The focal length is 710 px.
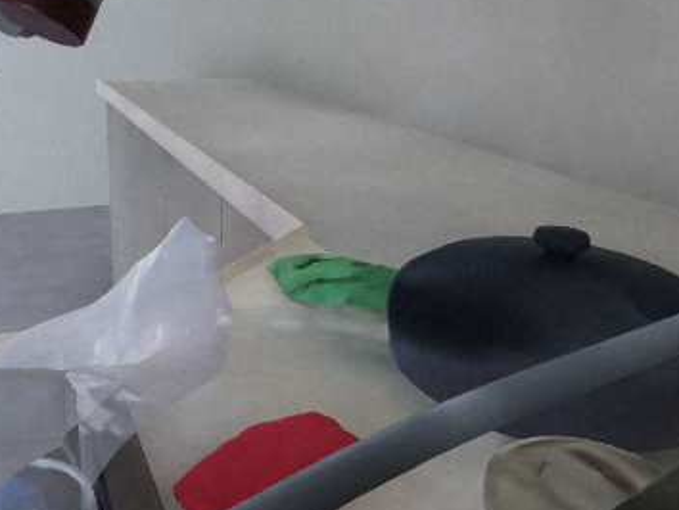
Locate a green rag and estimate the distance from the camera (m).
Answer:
(315, 286), 0.714 m

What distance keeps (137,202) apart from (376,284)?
156.3 cm

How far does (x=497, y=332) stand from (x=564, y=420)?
0.225 ft

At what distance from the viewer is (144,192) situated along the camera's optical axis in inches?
78.63

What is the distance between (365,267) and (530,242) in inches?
6.79

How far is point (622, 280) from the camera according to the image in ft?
1.876

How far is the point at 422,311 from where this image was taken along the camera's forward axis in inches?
21.85

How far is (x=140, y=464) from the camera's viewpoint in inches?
18.49

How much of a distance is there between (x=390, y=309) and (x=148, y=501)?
24.6 centimetres

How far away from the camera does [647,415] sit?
495mm

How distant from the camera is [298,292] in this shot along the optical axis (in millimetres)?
724

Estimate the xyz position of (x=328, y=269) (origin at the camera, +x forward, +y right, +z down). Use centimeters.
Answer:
(73.8, -1.2, 1.3)

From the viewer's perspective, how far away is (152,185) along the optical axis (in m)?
1.892

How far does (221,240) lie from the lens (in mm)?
1374

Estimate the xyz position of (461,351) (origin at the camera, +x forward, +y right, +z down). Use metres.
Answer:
(0.519, 0.083, 0.066)
